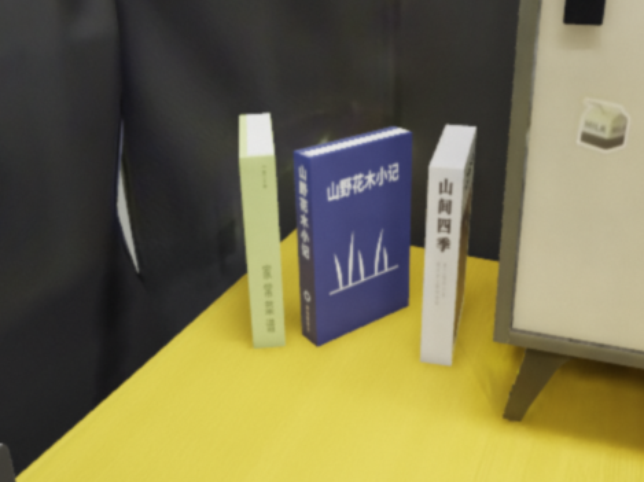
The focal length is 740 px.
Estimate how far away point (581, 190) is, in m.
0.658
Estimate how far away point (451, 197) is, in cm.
80.5
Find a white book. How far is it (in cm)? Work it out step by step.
Pixel: (449, 302)
Opposite edges: (437, 363), (454, 125)
Size in the image = √((454 − 437)² + (363 − 125)²) = 239 px
Actual size ≈ 29.1 cm
Depth = focal length × actual size ÷ size in the image = 740 × 29.1 ÷ 239 = 90.1 cm
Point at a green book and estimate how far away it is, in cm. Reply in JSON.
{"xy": [261, 198], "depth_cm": 85.2}
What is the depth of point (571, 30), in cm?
60.9
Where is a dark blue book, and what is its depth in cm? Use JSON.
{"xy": [350, 262], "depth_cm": 92.3}
